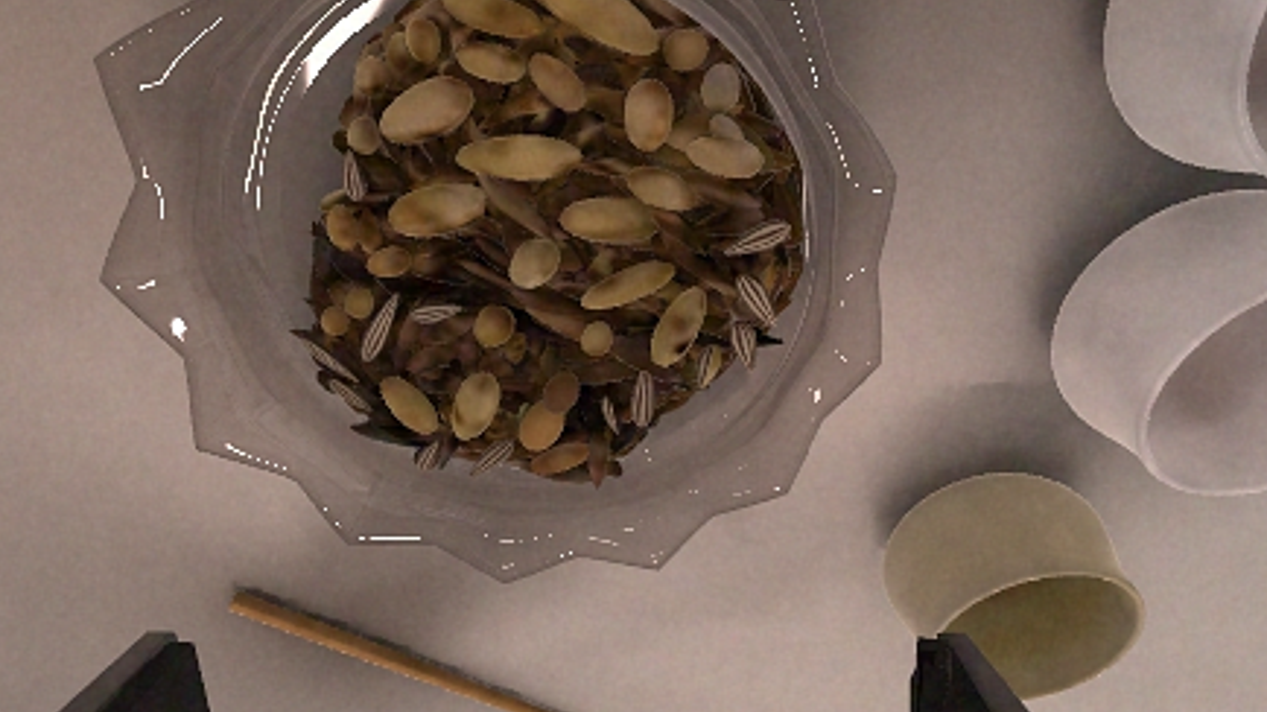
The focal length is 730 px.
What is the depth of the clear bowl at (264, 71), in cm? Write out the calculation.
Physical size ≈ 17.3 cm
Edges: (120, 220), (892, 199)
Size in the image = √((892 - 120)² + (220 - 199)²) = 772 px
Depth = focal length × physical size / size in the image = 730 × 17.3 / 772 = 16.4 cm
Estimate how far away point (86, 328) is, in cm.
22.8
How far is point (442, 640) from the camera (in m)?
0.323
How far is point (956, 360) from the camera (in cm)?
24.1
